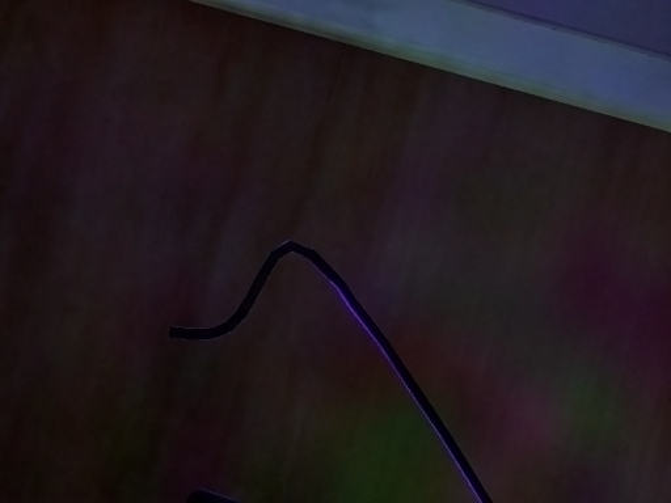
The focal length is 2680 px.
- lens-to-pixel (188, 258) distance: 7.3 feet.
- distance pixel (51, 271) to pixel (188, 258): 0.4 feet.
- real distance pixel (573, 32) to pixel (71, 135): 1.4 feet.
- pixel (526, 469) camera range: 7.3 feet.
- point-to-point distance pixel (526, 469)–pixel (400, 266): 0.6 feet.
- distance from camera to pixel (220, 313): 7.3 feet.
